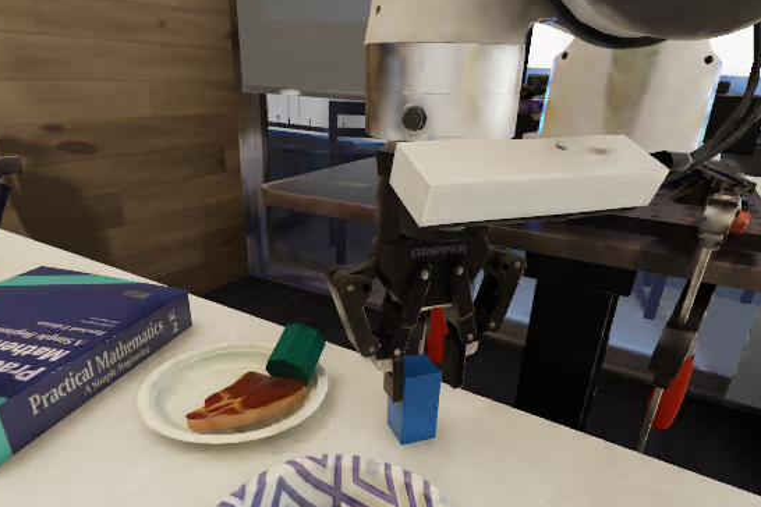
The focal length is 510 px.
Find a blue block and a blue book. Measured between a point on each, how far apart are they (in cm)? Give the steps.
Blue block: at (407, 429), depth: about 38.1 cm
Blue book: at (28, 336), depth: about 42.3 cm
Gap across the image: about 31.7 cm
Depth gap = 42.3 - 38.1 = 4.2 cm
Distance = sqrt(gap across the image^2 + depth gap^2) = sqrt(31.7^2 + 4.2^2) = 32.0 cm
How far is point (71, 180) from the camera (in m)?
1.803
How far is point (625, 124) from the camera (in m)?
0.458
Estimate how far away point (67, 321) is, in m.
0.451
